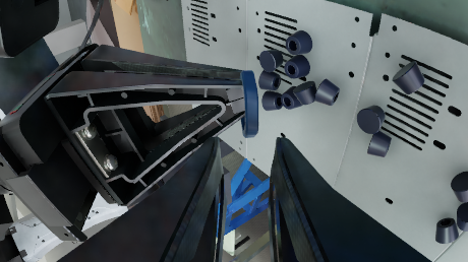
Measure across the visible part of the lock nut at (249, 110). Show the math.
Actual size ≈ 2.6 cm
Edge pixels: (248, 70), (250, 138)
Apparent size = sqrt((250 - 248)^2 + (138 - 70)^2) = 68 px
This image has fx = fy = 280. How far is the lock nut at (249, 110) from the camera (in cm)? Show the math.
Distance = focal length * actual size / apparent size = 280 * 2.6 / 68 = 10.7 cm
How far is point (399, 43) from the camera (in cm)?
14.8
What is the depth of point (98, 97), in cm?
10.4
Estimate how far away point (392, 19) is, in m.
0.146
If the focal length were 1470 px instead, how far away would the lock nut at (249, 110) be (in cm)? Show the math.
Distance = focal length * actual size / apparent size = 1470 * 2.6 / 68 = 56.2 cm
